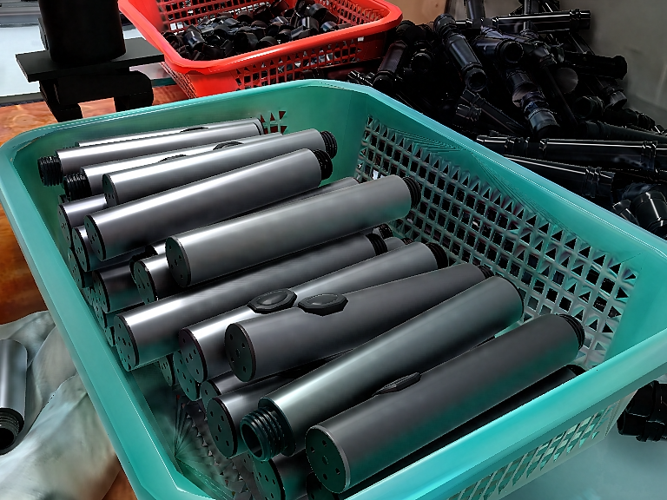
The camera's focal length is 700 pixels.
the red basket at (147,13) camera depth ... 92.0 centimeters.
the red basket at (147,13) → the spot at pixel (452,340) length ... 76.0 centimeters.
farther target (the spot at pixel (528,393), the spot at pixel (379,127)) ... The spot at pixel (379,127).
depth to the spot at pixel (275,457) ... 28.2 centimeters.
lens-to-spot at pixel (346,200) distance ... 37.9 centimeters.
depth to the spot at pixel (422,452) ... 28.6 centimeters.
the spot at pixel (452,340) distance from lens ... 31.6 centimeters.
